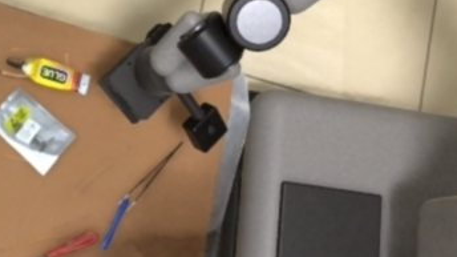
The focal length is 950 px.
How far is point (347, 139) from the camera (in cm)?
135.7
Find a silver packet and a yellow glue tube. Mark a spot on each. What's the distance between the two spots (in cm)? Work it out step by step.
Silver packet: at (33, 133), depth ≈ 121.2 cm
Yellow glue tube: at (49, 75), depth ≈ 123.0 cm
Gap in the image plane ≈ 7.7 cm
Depth gap = 123.0 − 121.2 = 1.8 cm
Total distance = √(gap in the image plane² + depth gap²) = √(7.7² + 1.8²) = 7.9 cm
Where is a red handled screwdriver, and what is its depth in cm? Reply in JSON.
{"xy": [51, 255], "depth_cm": 117.5}
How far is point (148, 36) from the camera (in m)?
1.125
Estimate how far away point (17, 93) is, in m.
1.222
